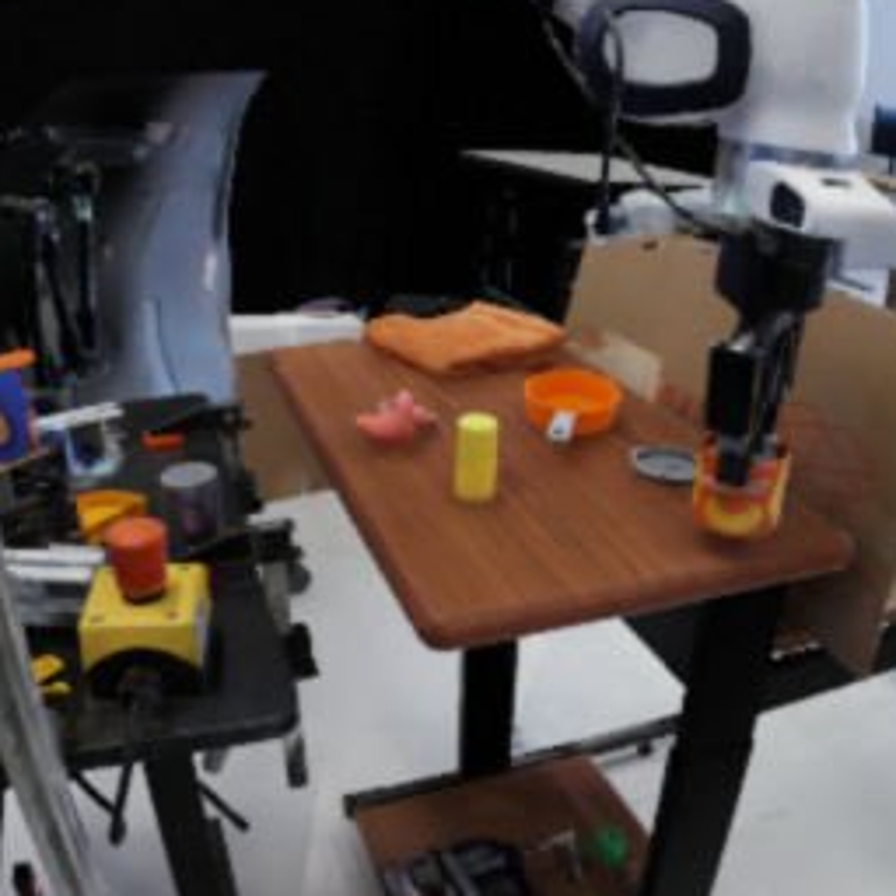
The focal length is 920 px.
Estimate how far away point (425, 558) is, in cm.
61.4
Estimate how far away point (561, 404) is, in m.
0.88
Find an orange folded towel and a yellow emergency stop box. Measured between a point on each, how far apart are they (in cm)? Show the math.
Orange folded towel: at (453, 344), depth ≈ 99.4 cm
Yellow emergency stop box: at (169, 631), depth ≈ 51.0 cm
Difference across the image ≈ 28.7 cm
Depth difference = 99.4 - 51.0 = 48.4 cm
Distance = √(difference across the image² + depth difference²) = √(28.7² + 48.4²) = 56.3 cm
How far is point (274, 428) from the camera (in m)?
2.25
